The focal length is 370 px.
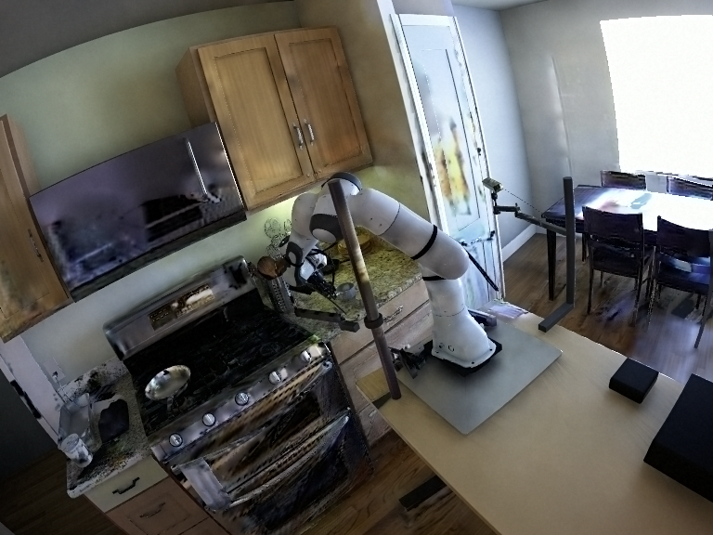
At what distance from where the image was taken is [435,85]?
1633 millimetres

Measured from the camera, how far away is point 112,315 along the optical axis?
1.465 meters

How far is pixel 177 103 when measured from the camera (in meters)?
1.484

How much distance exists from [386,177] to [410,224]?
947mm

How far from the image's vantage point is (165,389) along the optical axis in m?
1.264

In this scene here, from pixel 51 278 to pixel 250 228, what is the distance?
1024 millimetres

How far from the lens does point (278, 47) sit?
141.3 centimetres

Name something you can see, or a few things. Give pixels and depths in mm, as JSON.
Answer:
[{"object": "chair", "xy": [668, 232], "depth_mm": 1600}, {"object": "drawer", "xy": [169, 515], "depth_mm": 1117}, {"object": "cabinet door", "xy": [331, 114], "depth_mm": 1659}, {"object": "stove grate", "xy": [175, 354], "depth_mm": 1547}, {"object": "oven door", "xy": [340, 463], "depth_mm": 1538}]

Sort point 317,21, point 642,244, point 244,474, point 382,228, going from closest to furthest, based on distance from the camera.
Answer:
point 382,228 < point 244,474 < point 317,21 < point 642,244

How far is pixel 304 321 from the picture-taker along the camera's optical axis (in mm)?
1571

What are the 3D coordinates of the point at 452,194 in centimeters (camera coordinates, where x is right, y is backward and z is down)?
(49.4, -183.0, -37.4)

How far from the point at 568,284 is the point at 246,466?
4.536ft

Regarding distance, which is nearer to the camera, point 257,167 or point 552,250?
point 257,167

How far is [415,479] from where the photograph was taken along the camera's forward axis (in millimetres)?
1652

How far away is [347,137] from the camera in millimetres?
1739

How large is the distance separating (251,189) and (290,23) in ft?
3.495

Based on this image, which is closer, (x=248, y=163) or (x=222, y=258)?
(x=248, y=163)

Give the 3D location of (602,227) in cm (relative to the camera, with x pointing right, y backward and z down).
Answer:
(155.6, -197.5, -25.6)
